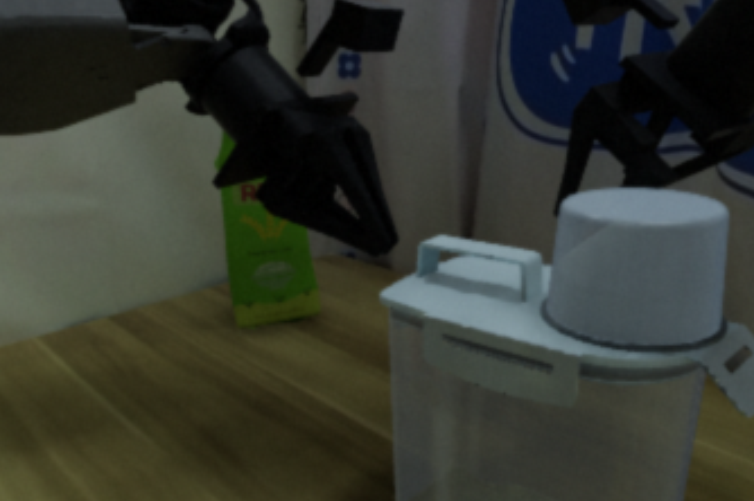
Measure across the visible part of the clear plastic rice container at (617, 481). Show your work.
Physical span ≈ 15.8 cm
Opposite edges: (393, 445), (683, 496)
Span in the image = √((683 - 393)² + (496 - 445)²) = 294 px
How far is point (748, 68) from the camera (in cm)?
37.8
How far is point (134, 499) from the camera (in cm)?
49.6
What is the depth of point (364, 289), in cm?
87.3
